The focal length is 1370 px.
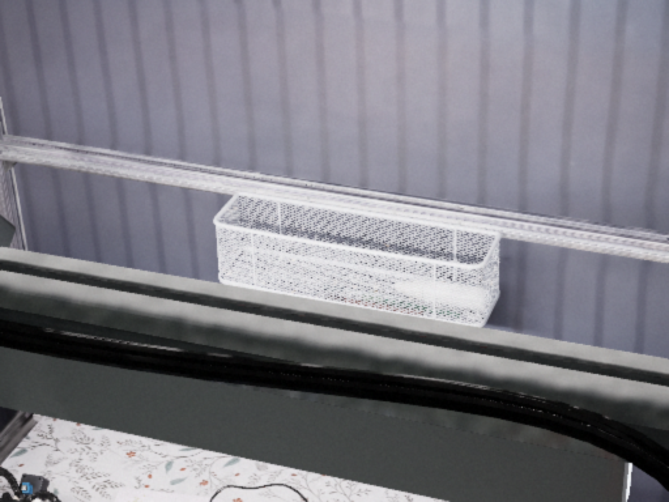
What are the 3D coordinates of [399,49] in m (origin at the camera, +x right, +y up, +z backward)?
(0.084, 0.263, -1.781)

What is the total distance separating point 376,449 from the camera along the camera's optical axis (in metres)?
0.733

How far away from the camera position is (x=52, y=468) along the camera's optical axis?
212.7 centimetres

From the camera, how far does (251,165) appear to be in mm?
1959

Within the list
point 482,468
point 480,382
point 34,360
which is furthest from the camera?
point 34,360

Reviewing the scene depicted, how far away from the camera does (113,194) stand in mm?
2078

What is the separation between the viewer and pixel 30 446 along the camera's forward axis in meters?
2.176

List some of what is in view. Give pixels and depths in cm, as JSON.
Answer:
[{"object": "white mesh basket", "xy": [421, 260], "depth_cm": 177.2}]

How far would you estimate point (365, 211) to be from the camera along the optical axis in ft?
6.177

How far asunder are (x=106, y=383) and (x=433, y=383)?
221 millimetres

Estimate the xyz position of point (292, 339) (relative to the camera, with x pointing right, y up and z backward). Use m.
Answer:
(-0.022, -0.045, -0.693)

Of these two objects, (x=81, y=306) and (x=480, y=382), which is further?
(x=81, y=306)

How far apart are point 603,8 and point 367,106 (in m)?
0.351

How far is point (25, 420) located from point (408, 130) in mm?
899

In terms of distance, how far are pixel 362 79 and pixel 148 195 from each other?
0.419 metres

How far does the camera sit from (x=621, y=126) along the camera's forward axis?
1720 millimetres

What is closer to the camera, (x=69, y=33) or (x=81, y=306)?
(x=81, y=306)

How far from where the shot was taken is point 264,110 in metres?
1.904
